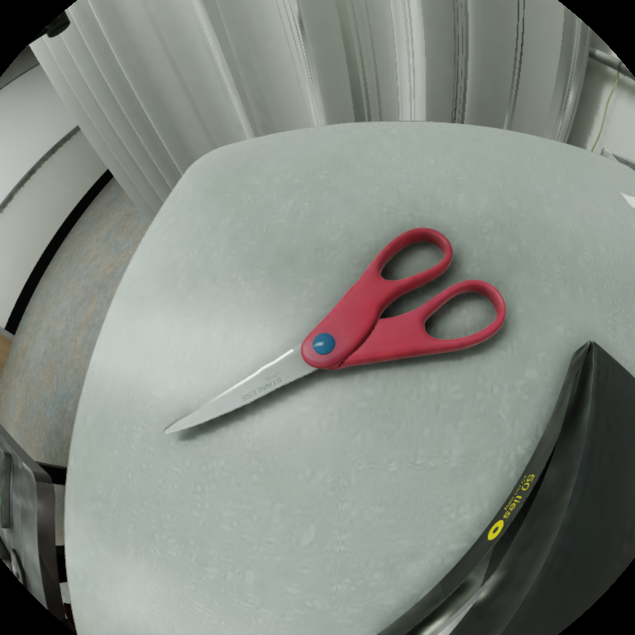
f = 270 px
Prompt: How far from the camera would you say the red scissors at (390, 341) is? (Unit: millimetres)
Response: 109

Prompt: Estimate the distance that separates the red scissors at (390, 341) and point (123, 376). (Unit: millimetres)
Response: 155

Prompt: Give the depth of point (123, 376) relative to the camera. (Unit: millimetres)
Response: 138

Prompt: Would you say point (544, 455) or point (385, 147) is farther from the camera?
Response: point (385, 147)

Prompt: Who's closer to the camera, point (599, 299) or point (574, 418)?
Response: point (574, 418)

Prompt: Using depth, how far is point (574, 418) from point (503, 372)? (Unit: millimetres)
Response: 40

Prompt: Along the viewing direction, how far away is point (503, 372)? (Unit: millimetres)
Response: 101

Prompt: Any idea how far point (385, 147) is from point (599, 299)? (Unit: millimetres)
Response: 199

